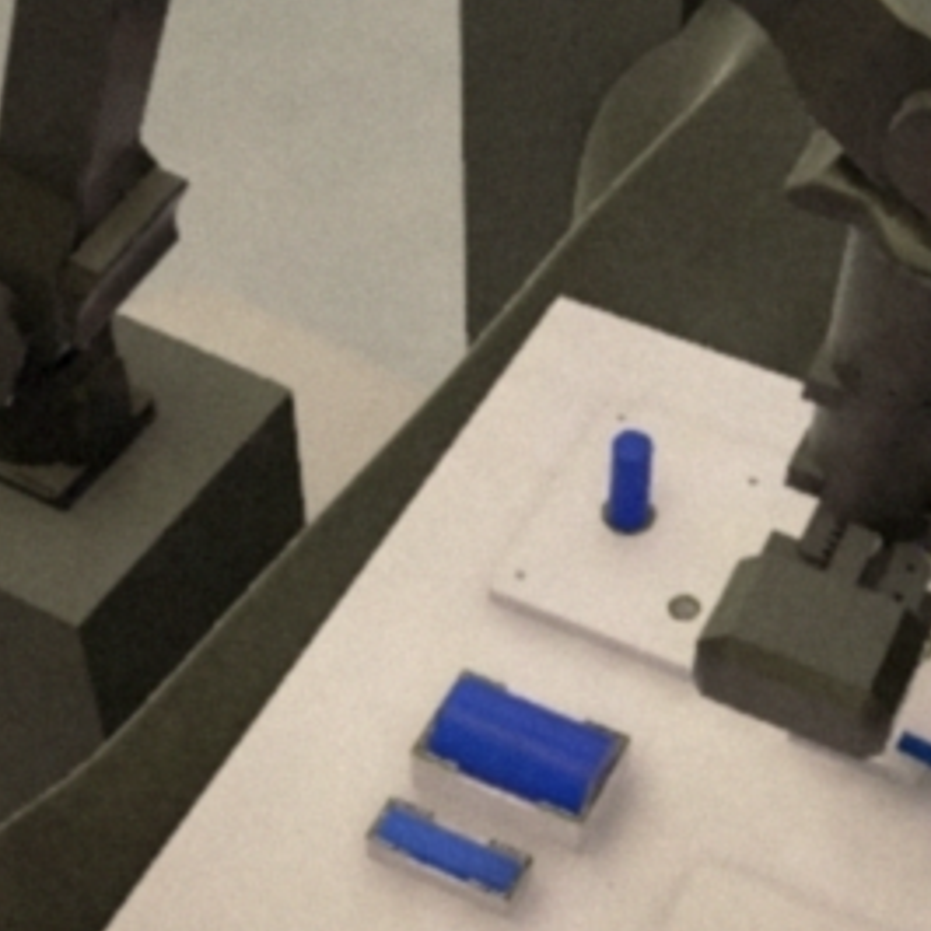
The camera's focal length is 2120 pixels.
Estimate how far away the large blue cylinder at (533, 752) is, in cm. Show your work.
Actual size ≈ 5.9 cm
Endpoints: (440, 714), (599, 780)
Size in the image = sqrt((599 - 440)^2 + (780 - 714)^2) = 172 px
Distance = focal length * actual size / size in the image = 2120 * 5.9 / 172 = 72.7 cm
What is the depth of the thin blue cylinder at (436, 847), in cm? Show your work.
Actual size ≈ 5.0 cm
Endpoints: (381, 824), (514, 881)
Size in the image = sqrt((514 - 381)^2 + (881 - 824)^2) = 145 px
Distance = focal length * actual size / size in the image = 2120 * 5.0 / 145 = 73.1 cm
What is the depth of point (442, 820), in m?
0.730
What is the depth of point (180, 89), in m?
2.166
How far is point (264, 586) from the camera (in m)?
0.802
